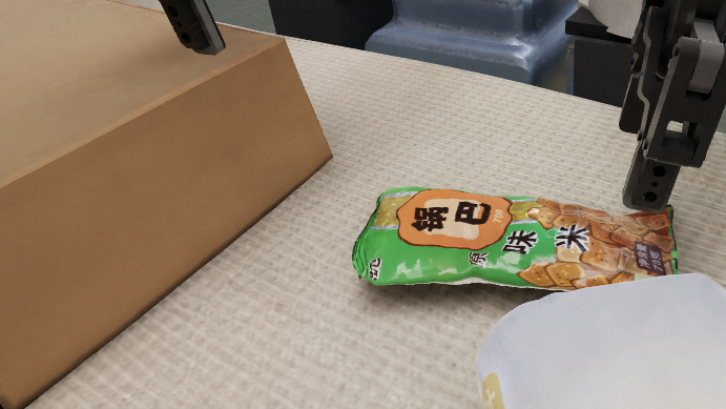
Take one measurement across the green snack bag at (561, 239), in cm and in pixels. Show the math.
Real size ≈ 19.3 cm
Opposite edges: (359, 234), (675, 243)
Size in the image = √((675 - 359)² + (243 - 234)²) = 316 px
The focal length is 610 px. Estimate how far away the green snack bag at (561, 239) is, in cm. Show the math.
Depth = focal length × real size / size in the image = 610 × 19.3 / 316 = 37.3 cm
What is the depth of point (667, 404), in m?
0.182
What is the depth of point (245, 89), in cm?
41.9
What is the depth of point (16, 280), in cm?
31.2
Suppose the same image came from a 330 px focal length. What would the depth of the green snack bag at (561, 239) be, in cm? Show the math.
Depth = focal length × real size / size in the image = 330 × 19.3 / 316 = 20.2 cm
